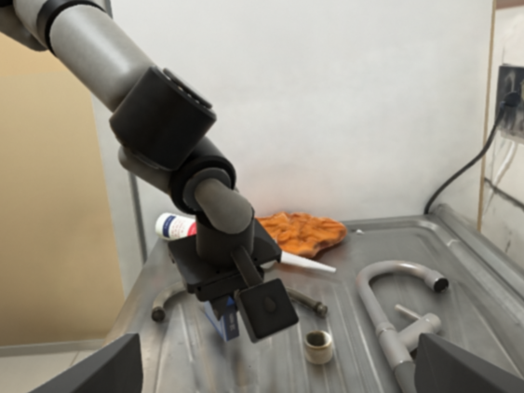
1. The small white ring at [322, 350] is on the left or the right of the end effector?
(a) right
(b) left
(a)
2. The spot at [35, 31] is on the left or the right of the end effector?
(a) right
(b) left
(b)
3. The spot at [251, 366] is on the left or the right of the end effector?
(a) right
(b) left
(b)
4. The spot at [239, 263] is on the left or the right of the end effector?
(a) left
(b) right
(a)
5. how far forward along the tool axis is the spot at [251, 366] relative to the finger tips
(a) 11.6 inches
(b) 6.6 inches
(a)
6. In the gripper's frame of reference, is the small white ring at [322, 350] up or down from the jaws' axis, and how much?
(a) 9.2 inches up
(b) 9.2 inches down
(b)
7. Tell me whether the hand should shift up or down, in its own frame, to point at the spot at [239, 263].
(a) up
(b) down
(b)
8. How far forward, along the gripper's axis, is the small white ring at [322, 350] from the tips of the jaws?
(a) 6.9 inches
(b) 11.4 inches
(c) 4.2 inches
(b)
